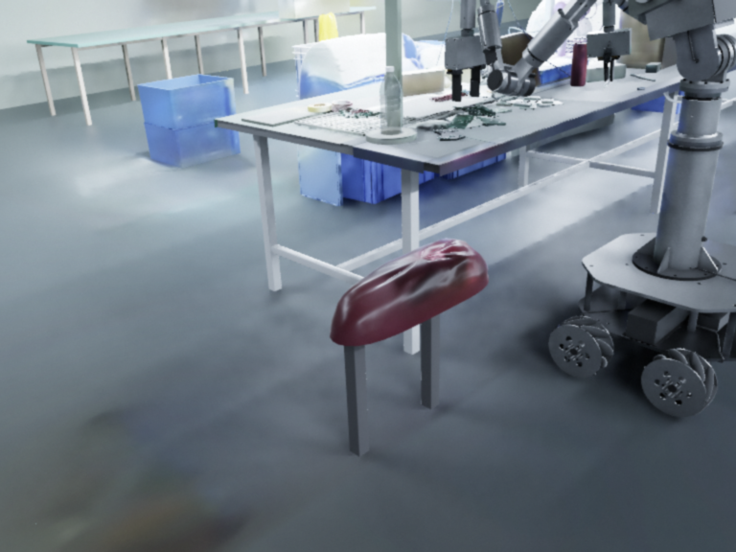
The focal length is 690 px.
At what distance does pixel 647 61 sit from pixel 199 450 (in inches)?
96.22

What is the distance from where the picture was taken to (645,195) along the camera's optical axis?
378.9 centimetres

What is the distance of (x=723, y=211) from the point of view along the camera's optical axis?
3529 millimetres

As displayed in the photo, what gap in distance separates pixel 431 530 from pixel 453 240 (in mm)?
755

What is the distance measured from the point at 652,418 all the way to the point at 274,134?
145.4cm

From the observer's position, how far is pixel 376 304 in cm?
162.8

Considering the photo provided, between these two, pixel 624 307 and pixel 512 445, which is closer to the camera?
pixel 512 445

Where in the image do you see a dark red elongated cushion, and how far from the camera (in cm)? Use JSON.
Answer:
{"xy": [410, 304], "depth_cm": 166.9}

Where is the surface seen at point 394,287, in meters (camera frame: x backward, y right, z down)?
(-1.667, 0.062, 0.027)

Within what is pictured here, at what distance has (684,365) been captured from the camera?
1.940 meters

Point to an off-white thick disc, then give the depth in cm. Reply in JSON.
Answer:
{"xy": [403, 136], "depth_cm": 205.3}

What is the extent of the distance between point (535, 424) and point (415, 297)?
0.612m

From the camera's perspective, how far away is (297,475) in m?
1.824

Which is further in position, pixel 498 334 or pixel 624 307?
pixel 498 334

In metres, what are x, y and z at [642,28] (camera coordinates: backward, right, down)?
(-2.999, 1.154, -1.045)

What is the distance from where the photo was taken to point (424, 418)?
2043 millimetres

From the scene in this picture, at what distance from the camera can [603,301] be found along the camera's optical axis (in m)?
2.365

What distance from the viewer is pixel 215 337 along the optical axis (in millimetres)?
2520

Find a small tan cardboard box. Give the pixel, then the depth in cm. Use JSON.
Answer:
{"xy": [424, 81], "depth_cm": 263.0}

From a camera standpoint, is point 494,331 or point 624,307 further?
point 494,331
